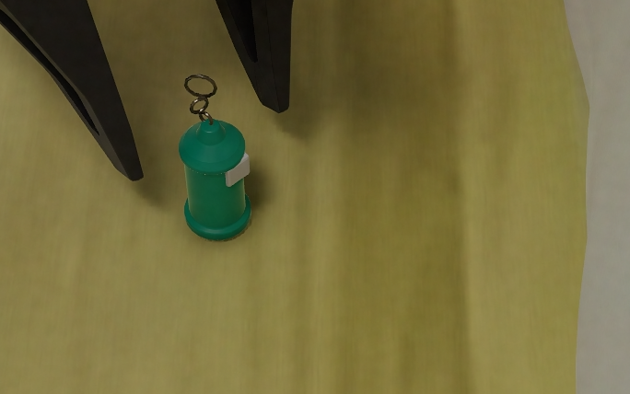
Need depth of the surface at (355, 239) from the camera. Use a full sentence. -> Measured from the camera, the surface at (355, 239) is 0.434 meters away.
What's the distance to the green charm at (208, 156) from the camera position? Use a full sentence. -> The depth of the green charm at (208, 156) is 0.409 meters.
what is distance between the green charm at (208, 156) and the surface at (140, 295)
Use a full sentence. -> From the green charm at (208, 156) to the surface at (140, 295) it is 0.046 meters.
